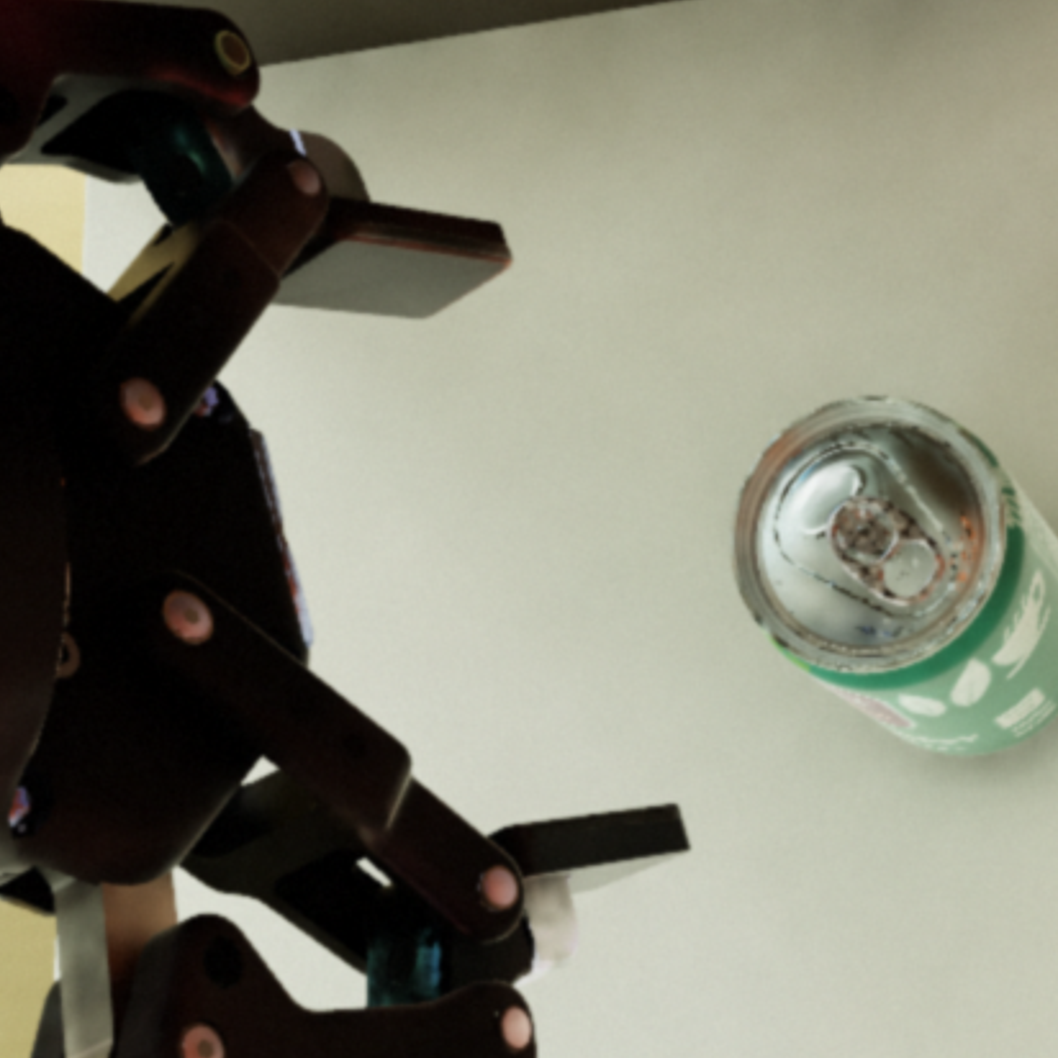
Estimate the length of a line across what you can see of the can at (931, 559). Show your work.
Physical size ~ 5.4 cm
Opposite edges: (814, 677), (1014, 477)
Apparent size = sqrt((1014 - 814)**2 + (677 - 477)**2) = 283 px
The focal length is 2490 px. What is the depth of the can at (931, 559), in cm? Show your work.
Distance from the camera = focal length * physical size / apparent size = 2490 * 5.4 / 283 = 47.5 cm
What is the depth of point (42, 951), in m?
1.576
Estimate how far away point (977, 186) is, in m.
0.592
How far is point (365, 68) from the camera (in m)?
0.650
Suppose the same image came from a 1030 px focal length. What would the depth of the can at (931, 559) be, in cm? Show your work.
Distance from the camera = focal length * physical size / apparent size = 1030 * 5.4 / 283 = 19.7 cm
